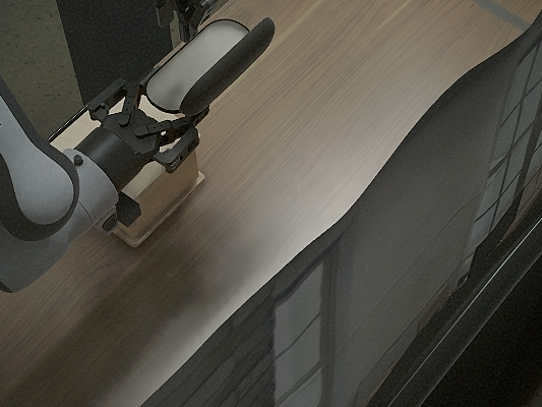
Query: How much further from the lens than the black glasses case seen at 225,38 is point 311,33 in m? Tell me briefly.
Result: Depth difference is 0.32 metres.
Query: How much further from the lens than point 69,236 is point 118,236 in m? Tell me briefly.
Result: Depth difference is 0.29 metres.
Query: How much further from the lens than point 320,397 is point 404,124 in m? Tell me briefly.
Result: Depth difference is 0.90 metres.
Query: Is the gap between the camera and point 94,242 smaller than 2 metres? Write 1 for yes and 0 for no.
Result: 1
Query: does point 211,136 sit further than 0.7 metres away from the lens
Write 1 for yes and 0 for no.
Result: 1
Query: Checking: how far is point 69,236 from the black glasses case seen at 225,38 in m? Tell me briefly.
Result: My estimate is 0.34 metres.
